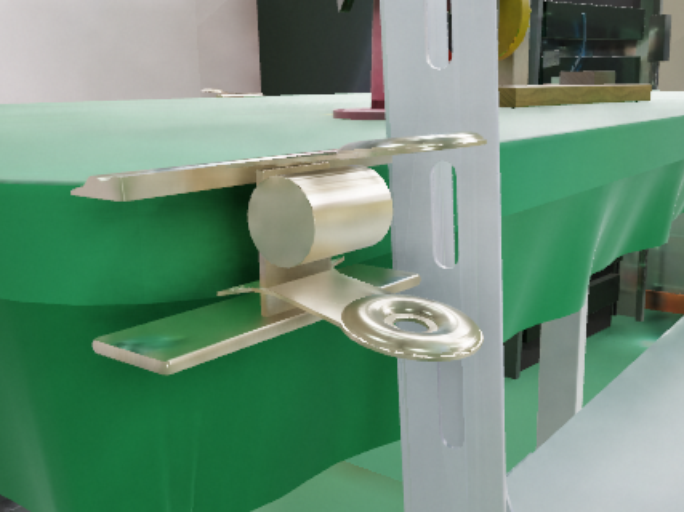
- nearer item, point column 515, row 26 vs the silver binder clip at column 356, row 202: silver binder clip at column 356, row 202
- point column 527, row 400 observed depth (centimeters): 207
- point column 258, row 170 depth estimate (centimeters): 15
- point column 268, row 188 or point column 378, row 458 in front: point column 268, row 188
